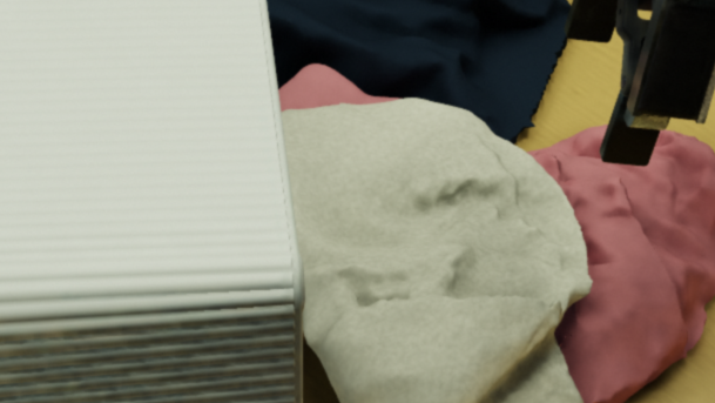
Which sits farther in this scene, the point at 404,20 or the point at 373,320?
the point at 404,20

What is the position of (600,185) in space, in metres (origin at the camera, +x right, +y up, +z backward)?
(0.125, 0.008, -1.189)

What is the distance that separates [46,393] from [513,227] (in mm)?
385

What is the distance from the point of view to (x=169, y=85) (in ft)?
2.92

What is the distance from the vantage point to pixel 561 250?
1142 millimetres

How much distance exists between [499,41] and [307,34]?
138 mm

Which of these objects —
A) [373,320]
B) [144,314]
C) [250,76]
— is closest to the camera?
[144,314]

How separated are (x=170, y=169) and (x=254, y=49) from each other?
0.08m

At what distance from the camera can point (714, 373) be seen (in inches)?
45.45

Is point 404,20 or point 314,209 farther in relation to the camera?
point 404,20

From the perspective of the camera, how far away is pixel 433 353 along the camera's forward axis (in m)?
1.07

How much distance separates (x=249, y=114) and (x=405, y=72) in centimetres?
41.2

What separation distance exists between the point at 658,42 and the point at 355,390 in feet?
0.76

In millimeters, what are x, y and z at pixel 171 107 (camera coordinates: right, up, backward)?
(-70, 36, -879)

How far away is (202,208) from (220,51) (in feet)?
0.31

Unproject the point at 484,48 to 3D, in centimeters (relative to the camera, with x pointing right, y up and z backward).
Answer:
(7.4, 8.9, -134.5)

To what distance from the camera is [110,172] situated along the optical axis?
2.781ft

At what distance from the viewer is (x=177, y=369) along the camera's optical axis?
0.83 meters

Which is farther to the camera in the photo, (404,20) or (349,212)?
(404,20)

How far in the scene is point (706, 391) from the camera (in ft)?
3.75

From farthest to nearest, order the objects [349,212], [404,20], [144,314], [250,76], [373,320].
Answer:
[404,20] > [349,212] > [373,320] > [250,76] > [144,314]

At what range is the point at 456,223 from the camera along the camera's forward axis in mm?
1156

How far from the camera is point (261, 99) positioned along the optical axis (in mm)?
885
